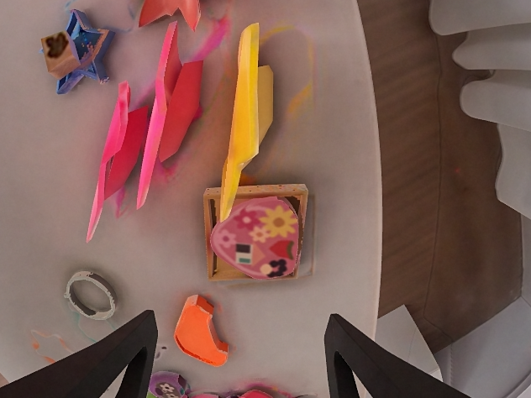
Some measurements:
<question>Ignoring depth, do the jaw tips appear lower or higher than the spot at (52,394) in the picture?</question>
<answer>The jaw tips are higher in the picture.</answer>
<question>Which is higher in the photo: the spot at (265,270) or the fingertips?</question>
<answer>The spot at (265,270) is higher in the photo.</answer>
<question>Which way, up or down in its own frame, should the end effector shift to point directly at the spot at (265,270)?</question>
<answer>In the gripper frame, the vertical direction toward the spot at (265,270) is down.</answer>
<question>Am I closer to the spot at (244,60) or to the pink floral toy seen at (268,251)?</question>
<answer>Looking at the spot at (244,60) and the pink floral toy seen at (268,251), the one closer to the robot's fingers is the pink floral toy seen at (268,251).</answer>
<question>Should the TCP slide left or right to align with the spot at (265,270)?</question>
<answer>To center on the spot at (265,270), the arm must translate right.</answer>
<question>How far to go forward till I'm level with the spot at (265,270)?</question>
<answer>The fingertips would draw level with the spot at (265,270) after a forward move of 5.7 centimetres.</answer>
